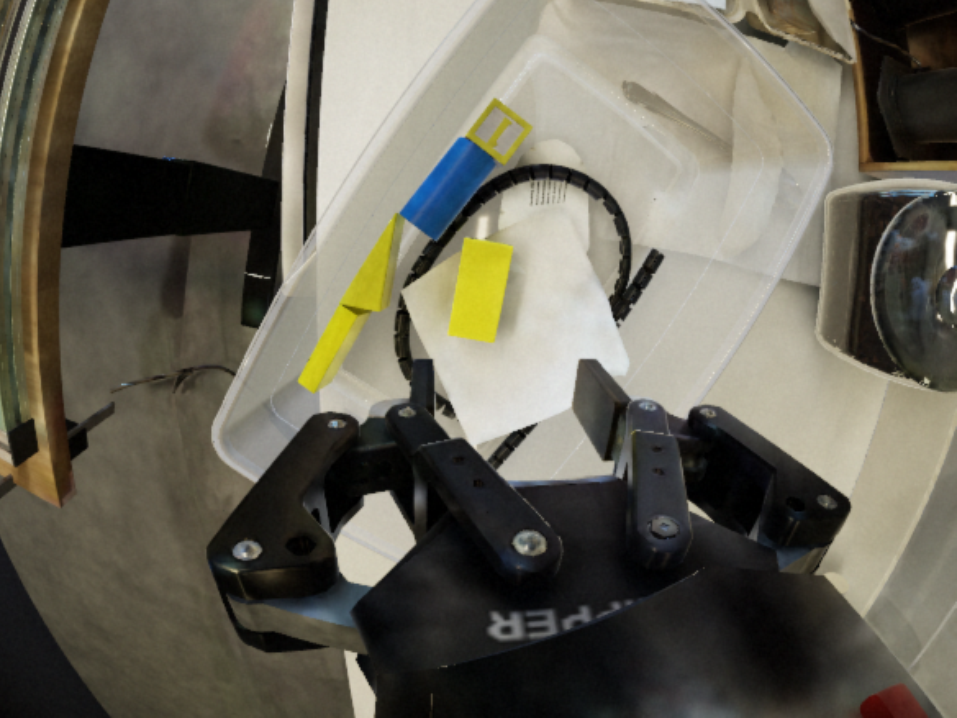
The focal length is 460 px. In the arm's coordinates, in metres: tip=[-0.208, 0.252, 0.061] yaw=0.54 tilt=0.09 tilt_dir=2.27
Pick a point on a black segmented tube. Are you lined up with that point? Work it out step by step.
Black segmented tube: pixel (587, 187)
Spot straight below the gripper: (475, 317)
Error right in the picture ≈ 0.071 m
Error up in the picture ≈ 0.082 m
Picture right, in the arm's axes = (cos(yaw), sin(yaw)) = (cos(0.54), sin(0.54)) = (0.858, 0.514)
Picture up, in the arm's axes = (-sin(yaw), cos(yaw)) = (-0.514, 0.858)
Move = error right × picture right + error up × picture up = 0.071 × (0.858, 0.514) + 0.082 × (-0.514, 0.858) = (0.019, 0.107) m
Target = tip + move = (-0.208, 0.252) + (0.019, 0.107) = (-0.189, 0.359) m
Distance to move = √(0.019² + 0.107²) = 0.109 m
Lined up (within 0.02 m)? 0.109 ≥ 0.02, so no
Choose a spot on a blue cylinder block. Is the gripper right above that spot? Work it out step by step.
Blue cylinder block: pixel (466, 179)
Spot straight below the gripper: (475, 317)
Error right in the picture ≈ -0.008 m
Error up in the picture ≈ 0.082 m
Picture right, in the arm's axes = (cos(yaw), sin(yaw)) = (cos(0.54), sin(0.54)) = (0.858, 0.514)
Picture up, in the arm's axes = (-sin(yaw), cos(yaw)) = (-0.514, 0.858)
Move = error right × picture right + error up × picture up = -0.008 × (0.858, 0.514) + 0.082 × (-0.514, 0.858) = (-0.049, 0.066) m
Target = tip + move = (-0.208, 0.252) + (-0.049, 0.066) = (-0.257, 0.318) m
Distance to move = √((-0.049)² + 0.066²) = 0.082 m
Lined up (within 0.02 m)? 0.082 ≥ 0.02, so no
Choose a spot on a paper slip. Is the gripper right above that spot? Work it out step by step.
Paper slip: pixel (567, 195)
Spot straight below the gripper: (475, 317)
Error right in the picture ≈ 0.061 m
Error up in the picture ≈ 0.077 m
Picture right, in the arm's axes = (cos(yaw), sin(yaw)) = (cos(0.54), sin(0.54)) = (0.858, 0.514)
Picture up, in the arm's axes = (-sin(yaw), cos(yaw)) = (-0.514, 0.858)
Move = error right × picture right + error up × picture up = 0.061 × (0.858, 0.514) + 0.077 × (-0.514, 0.858) = (0.013, 0.097) m
Target = tip + move = (-0.208, 0.252) + (0.013, 0.097) = (-0.195, 0.349) m
Distance to move = √(0.013² + 0.097²) = 0.098 m
Lined up (within 0.02 m)? 0.098 ≥ 0.02, so no
